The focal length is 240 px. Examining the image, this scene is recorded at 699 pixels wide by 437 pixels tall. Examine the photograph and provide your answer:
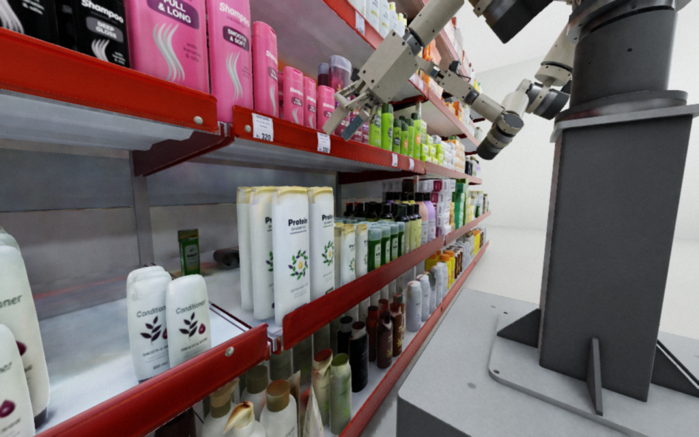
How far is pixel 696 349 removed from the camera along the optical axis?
45.8cm

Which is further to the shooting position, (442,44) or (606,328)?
(442,44)

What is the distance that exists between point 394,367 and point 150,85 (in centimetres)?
78.6

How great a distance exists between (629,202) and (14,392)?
0.67 m

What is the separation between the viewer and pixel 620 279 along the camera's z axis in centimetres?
33.6

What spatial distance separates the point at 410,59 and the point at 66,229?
0.84m

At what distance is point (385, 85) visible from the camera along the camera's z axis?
0.41 meters

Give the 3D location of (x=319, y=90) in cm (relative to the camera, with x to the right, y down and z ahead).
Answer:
(-6.7, -28.7, 53.2)

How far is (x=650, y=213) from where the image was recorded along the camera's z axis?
12.38 inches

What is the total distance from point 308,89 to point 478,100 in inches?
17.43

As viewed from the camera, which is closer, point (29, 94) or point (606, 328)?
point (29, 94)

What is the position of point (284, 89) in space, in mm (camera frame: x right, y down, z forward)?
(-124, -249, 456)

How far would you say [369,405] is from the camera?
573 mm

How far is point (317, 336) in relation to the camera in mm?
674

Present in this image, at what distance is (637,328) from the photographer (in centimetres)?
33.1

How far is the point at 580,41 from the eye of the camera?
0.37 m

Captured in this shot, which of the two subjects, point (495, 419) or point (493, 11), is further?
point (493, 11)
